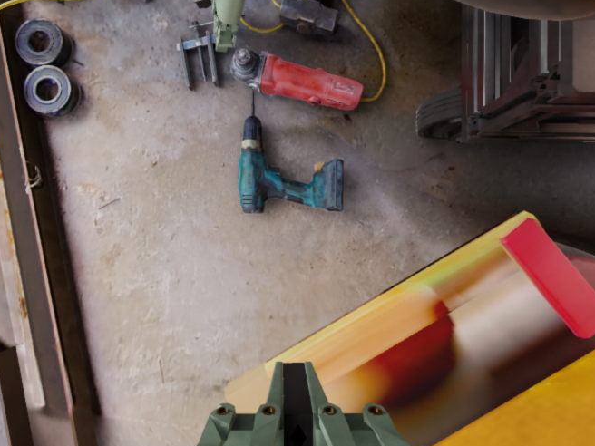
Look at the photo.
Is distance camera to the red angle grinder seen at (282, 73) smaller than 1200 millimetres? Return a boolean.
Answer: true
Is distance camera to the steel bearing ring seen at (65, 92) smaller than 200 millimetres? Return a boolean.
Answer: false
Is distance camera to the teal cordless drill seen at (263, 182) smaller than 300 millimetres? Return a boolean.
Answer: false
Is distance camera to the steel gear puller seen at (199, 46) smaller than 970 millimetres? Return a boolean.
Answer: true
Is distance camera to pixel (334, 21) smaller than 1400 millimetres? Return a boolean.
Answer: true
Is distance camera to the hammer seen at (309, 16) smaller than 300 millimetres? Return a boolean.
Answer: false
